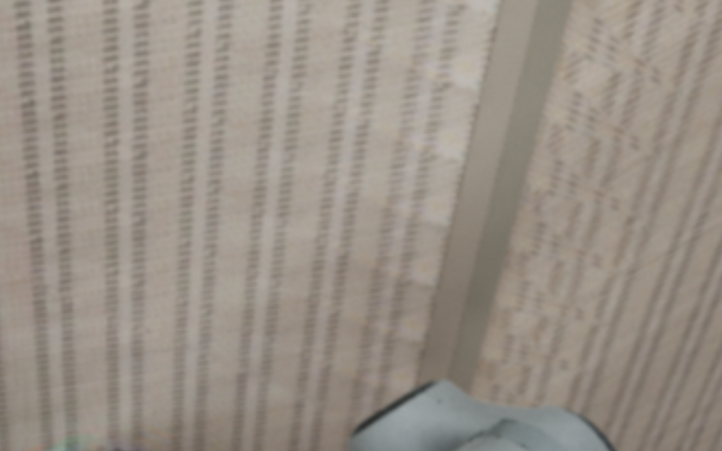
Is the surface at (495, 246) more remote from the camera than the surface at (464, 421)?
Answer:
Yes.
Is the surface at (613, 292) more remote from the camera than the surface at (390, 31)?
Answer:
Yes.
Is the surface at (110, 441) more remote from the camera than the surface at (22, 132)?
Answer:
Yes.
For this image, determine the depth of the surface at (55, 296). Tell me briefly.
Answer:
4.9 ft, roughly.
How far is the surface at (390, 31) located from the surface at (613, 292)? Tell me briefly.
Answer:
Straight line: 1.5 ft.
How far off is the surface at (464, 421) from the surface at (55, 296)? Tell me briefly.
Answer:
I get 1.6 ft.
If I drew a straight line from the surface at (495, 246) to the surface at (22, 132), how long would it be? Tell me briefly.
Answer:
Looks like 1.3 ft.
